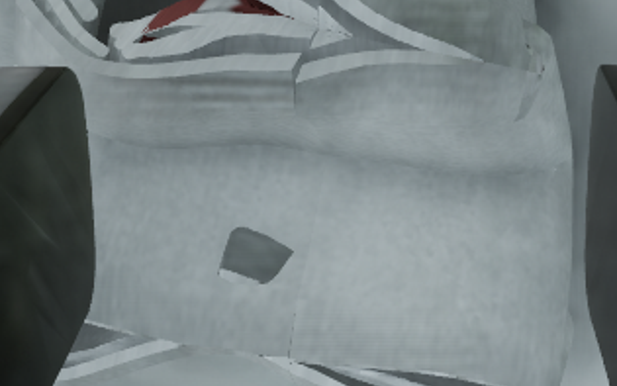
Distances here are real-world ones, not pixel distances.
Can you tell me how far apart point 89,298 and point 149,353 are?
0.260 ft

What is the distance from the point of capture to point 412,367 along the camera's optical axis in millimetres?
185

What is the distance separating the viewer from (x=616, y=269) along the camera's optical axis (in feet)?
0.33

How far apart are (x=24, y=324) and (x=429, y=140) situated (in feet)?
0.30

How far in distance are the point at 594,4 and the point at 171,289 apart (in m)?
0.08

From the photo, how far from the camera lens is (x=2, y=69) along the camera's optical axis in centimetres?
11.2

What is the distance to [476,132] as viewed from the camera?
179 millimetres

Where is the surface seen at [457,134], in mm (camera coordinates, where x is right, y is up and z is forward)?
(19, 7, 179)

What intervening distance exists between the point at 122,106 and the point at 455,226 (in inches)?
1.91

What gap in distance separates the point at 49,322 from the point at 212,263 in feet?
0.30

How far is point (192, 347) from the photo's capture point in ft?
0.65

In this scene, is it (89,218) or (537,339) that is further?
(537,339)

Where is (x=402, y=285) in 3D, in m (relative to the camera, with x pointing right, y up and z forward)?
(0.013, -0.012, 0.187)

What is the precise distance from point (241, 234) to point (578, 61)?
0.06 metres

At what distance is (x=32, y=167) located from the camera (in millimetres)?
102

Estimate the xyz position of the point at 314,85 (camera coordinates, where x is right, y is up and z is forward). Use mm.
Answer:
(1, 13, 171)

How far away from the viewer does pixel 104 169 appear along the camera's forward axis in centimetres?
19.5

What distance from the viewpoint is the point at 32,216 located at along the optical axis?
0.10 meters

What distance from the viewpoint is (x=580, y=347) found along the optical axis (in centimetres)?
22.7
